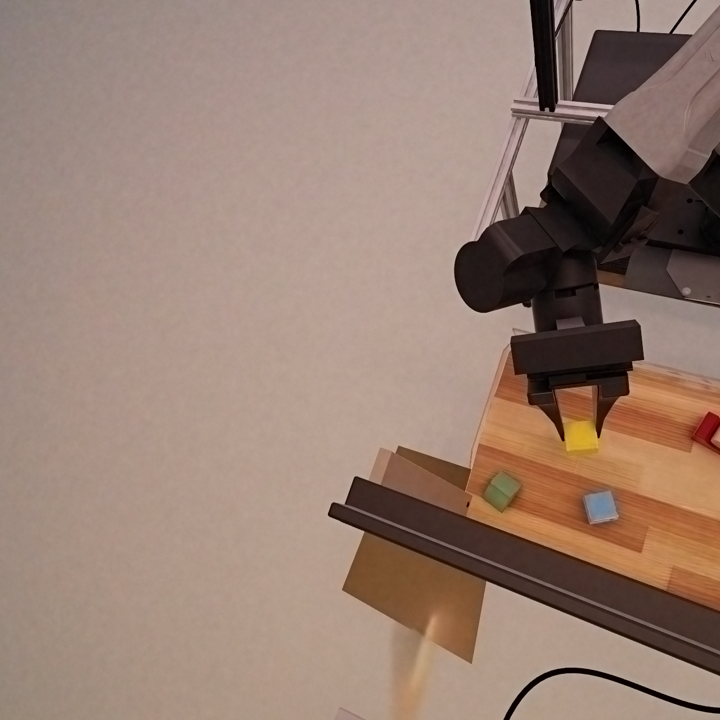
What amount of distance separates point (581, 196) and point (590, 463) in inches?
13.95

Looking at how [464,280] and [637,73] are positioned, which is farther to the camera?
[637,73]

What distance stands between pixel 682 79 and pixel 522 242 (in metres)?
0.14

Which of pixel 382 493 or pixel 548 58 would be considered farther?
pixel 548 58

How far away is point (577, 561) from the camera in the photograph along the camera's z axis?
359mm

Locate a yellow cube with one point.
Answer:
[585,436]

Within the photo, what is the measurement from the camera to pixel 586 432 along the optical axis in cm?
59.7

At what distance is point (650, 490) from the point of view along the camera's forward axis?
0.69 m

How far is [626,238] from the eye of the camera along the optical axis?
46.6 cm

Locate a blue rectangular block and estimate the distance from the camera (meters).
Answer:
[601, 502], 0.629 meters

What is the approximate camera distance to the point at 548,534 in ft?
2.32

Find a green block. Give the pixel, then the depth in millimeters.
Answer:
(506, 485), 723 millimeters

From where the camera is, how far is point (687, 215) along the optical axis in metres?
0.72

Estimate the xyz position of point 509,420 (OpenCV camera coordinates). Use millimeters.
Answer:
(179, 72, 755)

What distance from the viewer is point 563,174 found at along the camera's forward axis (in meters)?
0.48

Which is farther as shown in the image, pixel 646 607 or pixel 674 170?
pixel 674 170

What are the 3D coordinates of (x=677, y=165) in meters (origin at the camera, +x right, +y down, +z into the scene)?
(0.214, -0.131, 0.425)

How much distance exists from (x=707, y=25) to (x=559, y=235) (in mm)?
158

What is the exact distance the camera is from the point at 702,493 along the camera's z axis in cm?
66.9

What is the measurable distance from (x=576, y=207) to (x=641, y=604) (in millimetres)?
285
